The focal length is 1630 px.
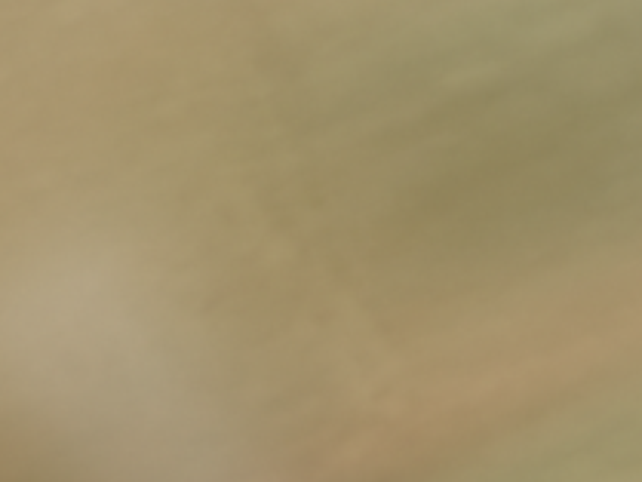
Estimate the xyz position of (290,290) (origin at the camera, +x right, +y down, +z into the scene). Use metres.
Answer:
(-0.003, 0.005, 0.150)

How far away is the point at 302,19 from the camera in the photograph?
0.502 ft

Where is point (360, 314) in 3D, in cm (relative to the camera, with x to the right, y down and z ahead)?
(0.4, 0.7, 15.2)

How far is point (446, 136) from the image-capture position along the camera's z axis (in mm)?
156

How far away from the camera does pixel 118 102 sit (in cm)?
14.8

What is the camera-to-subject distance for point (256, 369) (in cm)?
14.9

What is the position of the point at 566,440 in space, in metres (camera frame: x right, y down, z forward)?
(0.023, 0.019, 0.156)

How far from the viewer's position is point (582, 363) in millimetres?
157

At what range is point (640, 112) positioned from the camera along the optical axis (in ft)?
0.528

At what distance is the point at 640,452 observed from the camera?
0.518 ft

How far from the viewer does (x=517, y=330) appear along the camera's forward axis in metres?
0.156

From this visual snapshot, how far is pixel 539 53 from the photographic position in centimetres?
15.9

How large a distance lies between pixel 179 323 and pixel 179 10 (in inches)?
1.13
